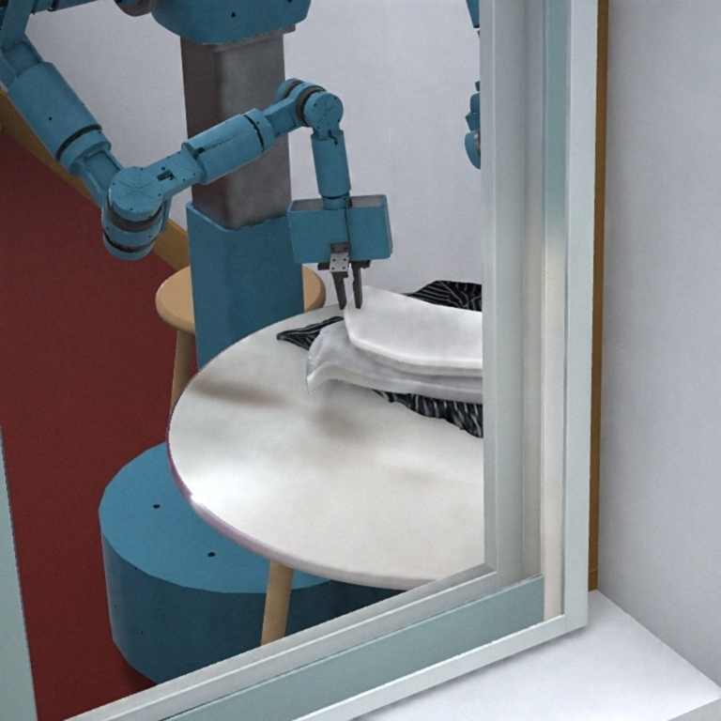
est. distance the folded white cloth seen at (x=329, y=351) to the spot at (x=681, y=268) (feet)	3.3
the folded white cloth seen at (x=329, y=351) z distance from camera (feet)	11.0
direct distance the spot at (x=284, y=658)–the spot at (x=484, y=21) (feet)	2.4
the spot at (x=484, y=21) depth value (feet)	7.7
the spot at (x=681, y=268) distance from viewpoint (feet)	7.9
the spot at (x=188, y=342) distance from lens (feet)	14.1
